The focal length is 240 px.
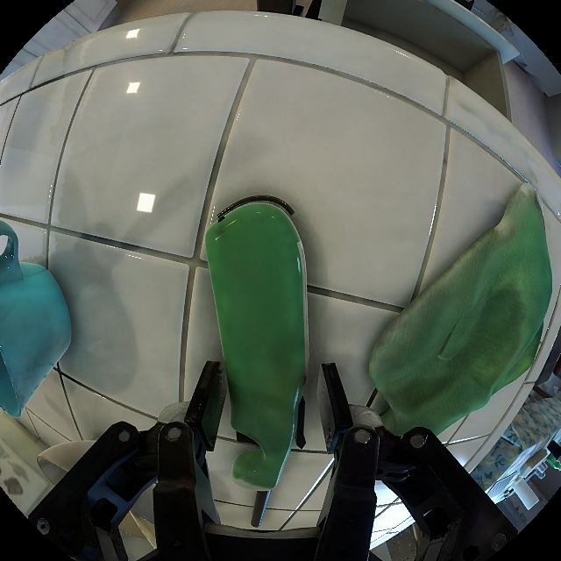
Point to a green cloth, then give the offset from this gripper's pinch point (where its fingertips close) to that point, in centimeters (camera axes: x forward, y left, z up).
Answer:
[411,360], offset (0.2, -7.6, 0.2)

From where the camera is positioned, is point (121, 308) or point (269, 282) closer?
point (269, 282)

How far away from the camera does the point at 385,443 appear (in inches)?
2.47

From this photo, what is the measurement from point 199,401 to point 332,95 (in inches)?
5.76

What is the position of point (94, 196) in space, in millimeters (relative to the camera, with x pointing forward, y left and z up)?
(97, 102, 46)

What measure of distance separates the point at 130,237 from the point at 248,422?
0.11 metres

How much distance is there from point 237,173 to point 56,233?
0.400 ft

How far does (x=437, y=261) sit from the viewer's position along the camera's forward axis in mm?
108

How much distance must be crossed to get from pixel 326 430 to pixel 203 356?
0.07 m

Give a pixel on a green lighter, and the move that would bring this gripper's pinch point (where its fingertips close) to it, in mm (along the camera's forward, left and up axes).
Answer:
(254, 312), offset (-23, 5, 34)

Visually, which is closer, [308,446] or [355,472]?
[355,472]

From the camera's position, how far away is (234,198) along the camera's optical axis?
10.0 centimetres

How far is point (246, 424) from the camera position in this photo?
103 millimetres

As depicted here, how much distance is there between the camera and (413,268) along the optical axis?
0.11m

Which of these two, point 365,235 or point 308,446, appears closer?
point 365,235

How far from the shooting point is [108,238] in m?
0.10

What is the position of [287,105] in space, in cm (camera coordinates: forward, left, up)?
(9.1, -0.3, 8.1)

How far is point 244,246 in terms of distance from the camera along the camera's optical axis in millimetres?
82

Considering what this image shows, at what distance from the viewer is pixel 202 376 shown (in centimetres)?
9.3
